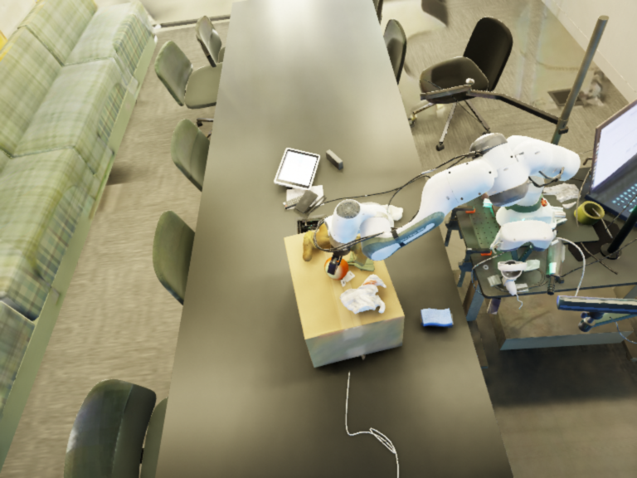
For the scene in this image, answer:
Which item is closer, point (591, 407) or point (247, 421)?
point (247, 421)

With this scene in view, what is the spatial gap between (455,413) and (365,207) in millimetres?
826

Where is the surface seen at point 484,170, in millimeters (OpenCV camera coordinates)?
(448, -184, 1112)

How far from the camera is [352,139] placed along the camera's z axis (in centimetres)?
241.4

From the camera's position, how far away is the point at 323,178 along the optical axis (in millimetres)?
2251

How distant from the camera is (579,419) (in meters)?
2.050

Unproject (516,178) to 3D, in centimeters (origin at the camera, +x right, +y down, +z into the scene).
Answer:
(55.4, -16.9, 115.7)

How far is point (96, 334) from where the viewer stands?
2.653 m

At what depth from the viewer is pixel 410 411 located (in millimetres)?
1492

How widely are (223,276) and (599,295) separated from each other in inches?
75.54

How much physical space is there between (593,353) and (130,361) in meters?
2.647

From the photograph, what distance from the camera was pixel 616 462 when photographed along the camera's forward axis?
1.925 meters

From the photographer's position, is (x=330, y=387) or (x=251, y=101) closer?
(x=330, y=387)

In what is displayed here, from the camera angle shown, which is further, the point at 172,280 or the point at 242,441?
the point at 172,280

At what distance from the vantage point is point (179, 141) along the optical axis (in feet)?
8.336

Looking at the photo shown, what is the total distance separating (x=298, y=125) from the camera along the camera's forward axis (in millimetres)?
2553

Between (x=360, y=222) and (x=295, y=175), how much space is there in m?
1.032
